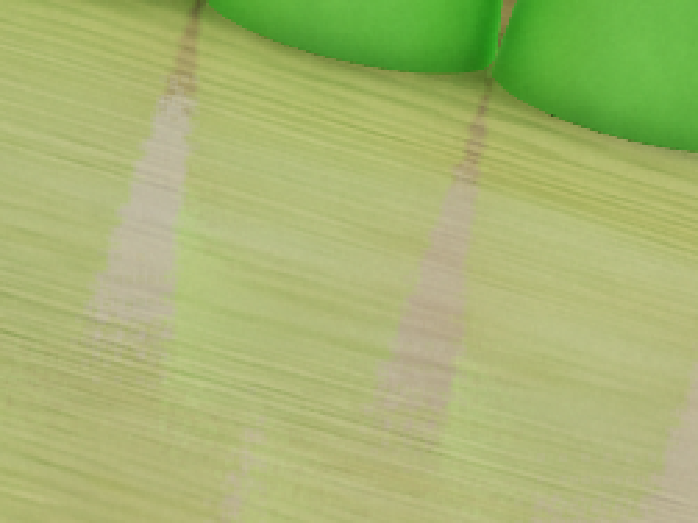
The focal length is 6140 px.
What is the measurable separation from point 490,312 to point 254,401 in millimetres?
89

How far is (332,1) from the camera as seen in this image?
48.42 inches

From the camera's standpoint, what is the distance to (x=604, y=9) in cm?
122.1

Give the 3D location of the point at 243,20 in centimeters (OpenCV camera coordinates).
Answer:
(-2.1, -4.9, 123.9)

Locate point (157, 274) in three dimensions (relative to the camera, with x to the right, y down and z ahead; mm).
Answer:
(-33, 2, 1068)

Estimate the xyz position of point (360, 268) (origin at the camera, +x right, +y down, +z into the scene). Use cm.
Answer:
(0.2, 0.1, 109.8)

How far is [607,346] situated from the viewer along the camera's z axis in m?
1.09

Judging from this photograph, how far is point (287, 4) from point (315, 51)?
1.1cm

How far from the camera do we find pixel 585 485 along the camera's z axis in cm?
100.8

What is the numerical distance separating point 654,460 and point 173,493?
0.347 feet

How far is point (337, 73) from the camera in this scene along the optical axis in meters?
1.22

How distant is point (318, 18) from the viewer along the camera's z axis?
123.1cm

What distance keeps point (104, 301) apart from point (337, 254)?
0.231 feet

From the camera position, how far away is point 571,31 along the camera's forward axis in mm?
1225

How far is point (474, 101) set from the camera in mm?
1225

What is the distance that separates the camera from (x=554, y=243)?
1.14m
